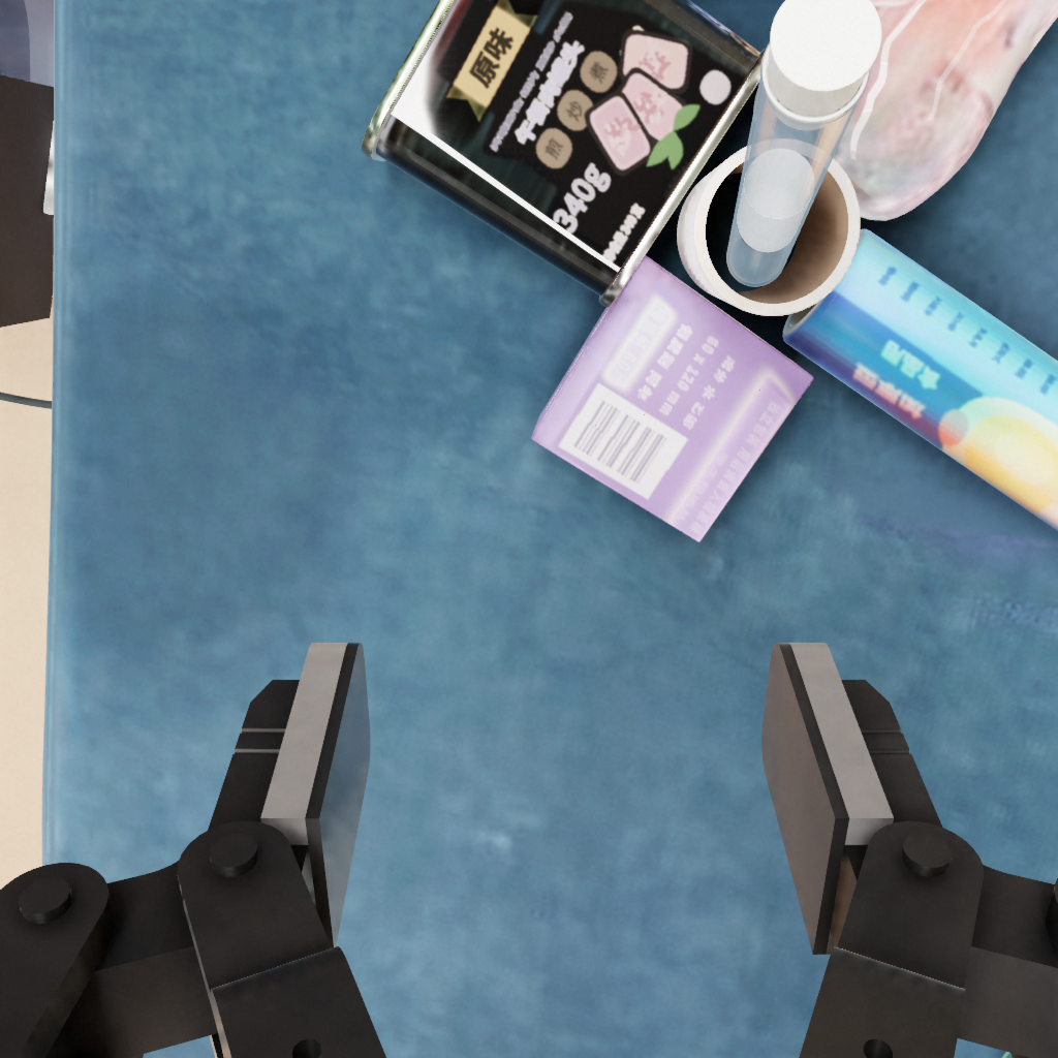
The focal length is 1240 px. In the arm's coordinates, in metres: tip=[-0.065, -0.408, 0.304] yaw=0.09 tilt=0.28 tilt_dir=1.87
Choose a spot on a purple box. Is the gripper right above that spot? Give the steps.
Purple box: at (707, 379)
Spot straight below the gripper: (588, 422)
Offset right in the image: about 0.038 m
Offset up in the image: about 0.015 m
Image right, in the arm's axes = (cos(yaw), sin(yaw)) = (cos(0.09), sin(0.09)) = (0.996, 0.090)
Image up, in the arm's axes = (-sin(yaw), cos(yaw)) = (-0.090, 0.996)
Move = offset right * image right + offset up * image up = 0.038 * (0.996, 0.090) + 0.015 * (-0.090, 0.996) = (0.036, 0.018) m
Target = tip + move = (-0.065, -0.408) + (0.036, 0.018) = (-0.029, -0.390) m
Distance to move = sqrt(0.036^2 + 0.018^2) = 0.040 m
Lined up (within 0.02 m)? 0.040 >= 0.02, so no
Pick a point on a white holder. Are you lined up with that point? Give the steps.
White holder: at (809, 263)
Spot straight below the gripper: (588, 422)
Offset right in the image: about 0.068 m
Offset up in the image: about 0.051 m
Image right, in the arm's axes = (cos(yaw), sin(yaw)) = (cos(0.09), sin(0.09)) = (0.996, 0.090)
Image up, in the arm's axes = (-sin(yaw), cos(yaw)) = (-0.090, 0.996)
Move = offset right * image right + offset up * image up = 0.068 * (0.996, 0.090) + 0.051 * (-0.090, 0.996) = (0.063, 0.057) m
Target = tip + move = (-0.065, -0.408) + (0.063, 0.057) = (-0.002, -0.351) m
Distance to move = sqrt(0.063^2 + 0.057^2) = 0.085 m
Lined up (within 0.02 m)? 0.085 >= 0.02, so no
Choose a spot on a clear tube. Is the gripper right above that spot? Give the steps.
Clear tube: at (778, 198)
Spot straight below the gripper: (588, 422)
Offset right in the image: about 0.046 m
Offset up in the image: about 0.070 m
Image right, in the arm's axes = (cos(yaw), sin(yaw)) = (cos(0.09), sin(0.09)) = (0.996, 0.090)
Image up, in the arm's axes = (-sin(yaw), cos(yaw)) = (-0.090, 0.996)
Move = offset right * image right + offset up * image up = 0.046 * (0.996, 0.090) + 0.070 * (-0.090, 0.996) = (0.040, 0.074) m
Target = tip + move = (-0.065, -0.408) + (0.040, 0.074) = (-0.025, -0.334) m
Distance to move = sqrt(0.040^2 + 0.074^2) = 0.084 m
Lined up (within 0.02 m)? 0.084 >= 0.02, so no
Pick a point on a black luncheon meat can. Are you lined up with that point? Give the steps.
Black luncheon meat can: at (600, 110)
Spot straight below the gripper: (588, 422)
Offset right in the image: about 0.003 m
Offset up in the image: about 0.097 m
Image right, in the arm's axes = (cos(yaw), sin(yaw)) = (cos(0.09), sin(0.09)) = (0.996, 0.090)
Image up, in the arm's axes = (-sin(yaw), cos(yaw)) = (-0.090, 0.996)
Move = offset right * image right + offset up * image up = 0.003 * (0.996, 0.090) + 0.097 * (-0.090, 0.996) = (-0.006, 0.097) m
Target = tip + move = (-0.065, -0.408) + (-0.006, 0.097) = (-0.071, -0.311) m
Distance to move = sqrt((-0.006)^2 + 0.097^2) = 0.097 m
Lined up (within 0.02 m)? 0.097 >= 0.02, so no
